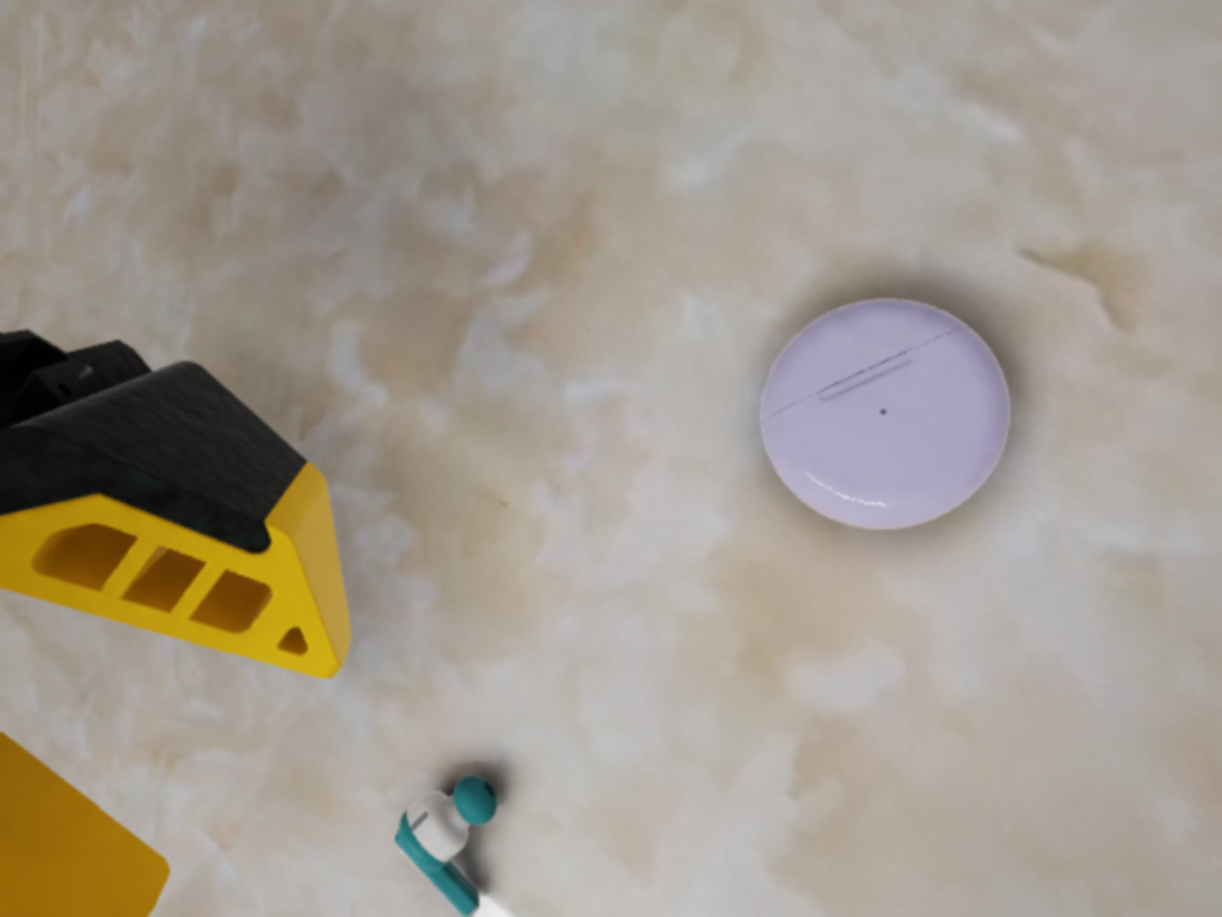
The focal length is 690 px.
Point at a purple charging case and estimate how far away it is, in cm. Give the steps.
Location: (938, 398)
Edges: (800, 499), (970, 328)
Size in pixels = √((970 − 800)² + (499 − 328)²) = 241 px
Actual size ≈ 4.9 cm
Depth = focal length × actual size ÷ size in pixels = 690 × 4.9 ÷ 241 = 14.0 cm
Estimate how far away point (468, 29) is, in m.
0.222
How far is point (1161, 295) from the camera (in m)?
0.149
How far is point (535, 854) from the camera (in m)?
0.179
